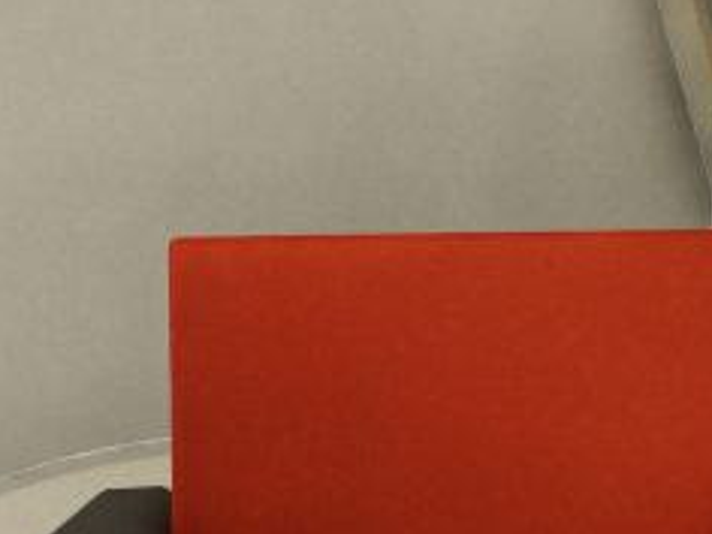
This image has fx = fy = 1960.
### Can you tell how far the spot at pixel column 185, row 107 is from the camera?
24.3cm

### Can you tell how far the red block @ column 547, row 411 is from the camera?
9.9cm

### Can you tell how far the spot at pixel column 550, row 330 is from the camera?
9.9cm

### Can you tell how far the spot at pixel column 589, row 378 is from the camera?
9.9cm

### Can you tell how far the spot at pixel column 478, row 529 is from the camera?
9.8cm

